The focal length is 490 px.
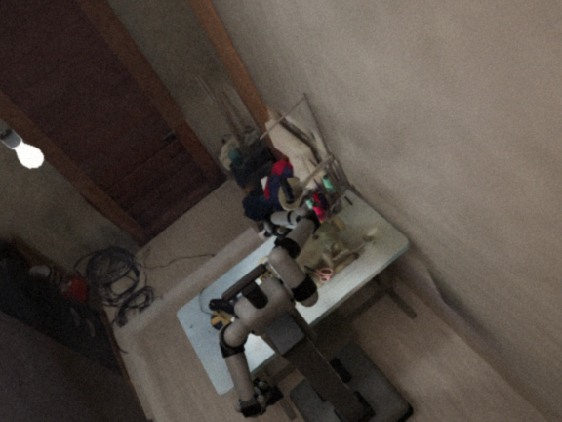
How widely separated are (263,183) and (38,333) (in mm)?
1500

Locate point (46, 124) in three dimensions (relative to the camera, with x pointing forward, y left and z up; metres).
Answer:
(3.088, 1.480, 0.544)

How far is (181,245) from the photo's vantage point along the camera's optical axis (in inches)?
151.88

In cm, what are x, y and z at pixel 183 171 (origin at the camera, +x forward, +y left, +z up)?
(382.1, 76.1, 30.9)

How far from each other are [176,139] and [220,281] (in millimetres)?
1521

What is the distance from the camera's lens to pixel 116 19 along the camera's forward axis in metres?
2.943

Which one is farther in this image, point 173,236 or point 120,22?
point 173,236

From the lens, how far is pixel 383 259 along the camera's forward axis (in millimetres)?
2221

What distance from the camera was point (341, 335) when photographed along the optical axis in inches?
111.64

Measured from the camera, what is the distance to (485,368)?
2.530m

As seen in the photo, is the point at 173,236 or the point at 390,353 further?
the point at 173,236

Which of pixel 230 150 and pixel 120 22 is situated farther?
pixel 230 150

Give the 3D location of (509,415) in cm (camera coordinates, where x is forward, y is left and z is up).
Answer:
(236.6, -112.5, -100.6)

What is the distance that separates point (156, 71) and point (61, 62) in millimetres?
589

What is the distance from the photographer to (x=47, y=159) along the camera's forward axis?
320.1cm

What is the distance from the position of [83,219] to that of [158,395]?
1.389 meters

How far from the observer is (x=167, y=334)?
3400 millimetres

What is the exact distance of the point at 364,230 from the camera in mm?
2355

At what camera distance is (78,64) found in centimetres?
299.0

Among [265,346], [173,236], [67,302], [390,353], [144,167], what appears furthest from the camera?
[173,236]

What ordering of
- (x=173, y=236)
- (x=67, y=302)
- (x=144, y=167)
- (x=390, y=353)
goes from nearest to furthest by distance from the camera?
(x=390, y=353) → (x=67, y=302) → (x=144, y=167) → (x=173, y=236)

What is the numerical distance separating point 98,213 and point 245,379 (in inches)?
90.64

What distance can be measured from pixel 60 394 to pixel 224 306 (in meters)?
0.995
